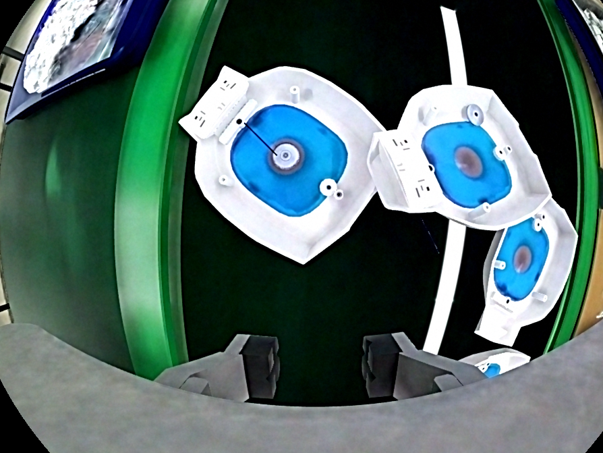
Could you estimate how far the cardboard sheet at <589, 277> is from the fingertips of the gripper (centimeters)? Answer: 29.5 cm
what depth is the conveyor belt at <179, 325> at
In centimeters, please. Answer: 15.2 cm
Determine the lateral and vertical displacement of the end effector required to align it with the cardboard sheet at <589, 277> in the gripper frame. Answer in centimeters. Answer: right 28.9 cm / down 1.2 cm
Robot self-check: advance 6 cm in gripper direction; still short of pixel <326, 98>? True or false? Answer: false
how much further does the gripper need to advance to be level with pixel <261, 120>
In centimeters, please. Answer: 5.2 cm
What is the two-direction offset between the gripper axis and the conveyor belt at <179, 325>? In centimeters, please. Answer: left 10.6 cm / down 2.9 cm
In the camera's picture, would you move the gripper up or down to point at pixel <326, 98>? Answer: up
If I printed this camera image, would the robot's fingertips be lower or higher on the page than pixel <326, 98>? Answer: lower
